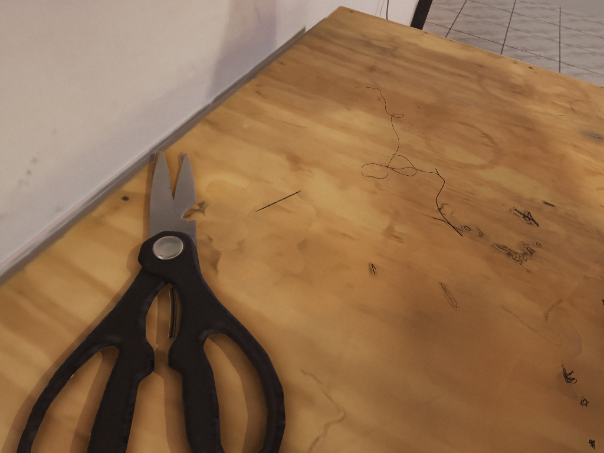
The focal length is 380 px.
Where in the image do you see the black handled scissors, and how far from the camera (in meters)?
(109,426), 0.154 meters

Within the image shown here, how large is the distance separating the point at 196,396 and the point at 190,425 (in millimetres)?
11

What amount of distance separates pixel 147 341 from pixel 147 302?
2.0 cm

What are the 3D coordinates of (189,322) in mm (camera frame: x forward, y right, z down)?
(186, -55, 47)

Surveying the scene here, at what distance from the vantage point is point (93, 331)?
7.01 inches

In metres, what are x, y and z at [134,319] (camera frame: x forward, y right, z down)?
(0.184, -0.080, 0.045)

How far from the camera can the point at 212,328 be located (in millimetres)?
187

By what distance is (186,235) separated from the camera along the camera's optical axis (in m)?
0.223

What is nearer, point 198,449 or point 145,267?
point 198,449

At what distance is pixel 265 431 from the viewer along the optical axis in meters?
0.162

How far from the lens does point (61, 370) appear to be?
166mm

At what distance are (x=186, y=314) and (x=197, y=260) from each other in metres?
0.034

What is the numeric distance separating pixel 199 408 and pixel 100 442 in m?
0.038

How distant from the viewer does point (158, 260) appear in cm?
20.9

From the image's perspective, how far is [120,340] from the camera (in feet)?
0.581

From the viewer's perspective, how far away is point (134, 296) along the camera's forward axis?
19.2 centimetres

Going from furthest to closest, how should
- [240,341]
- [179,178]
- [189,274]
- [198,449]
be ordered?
[179,178]
[189,274]
[240,341]
[198,449]

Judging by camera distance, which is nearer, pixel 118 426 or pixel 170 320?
pixel 118 426
